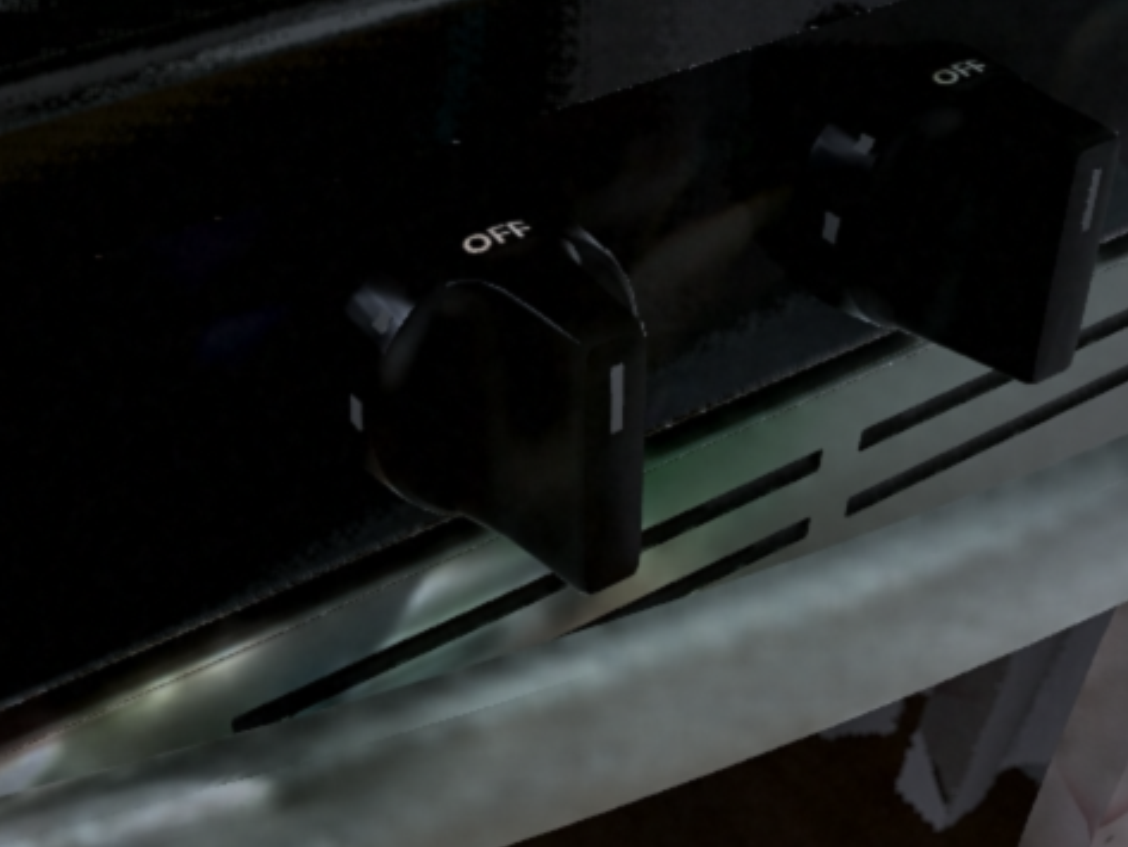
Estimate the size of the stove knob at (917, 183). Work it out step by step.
Real size ≈ 5.0 cm
Endpoints: (815, 143), (1096, 254)
Size in the image = √((1096 - 815)² + (254 - 143)²) = 302 px
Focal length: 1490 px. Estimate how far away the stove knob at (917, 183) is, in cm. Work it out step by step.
Depth = focal length · real size / size in the image = 1490 · 5.0 / 302 = 24.7 cm
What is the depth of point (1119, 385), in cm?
37.2
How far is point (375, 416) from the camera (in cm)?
22.2
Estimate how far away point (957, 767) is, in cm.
45.7
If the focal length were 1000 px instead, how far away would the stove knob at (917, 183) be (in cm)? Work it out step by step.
Depth = focal length · real size / size in the image = 1000 · 5.0 / 302 = 16.6 cm
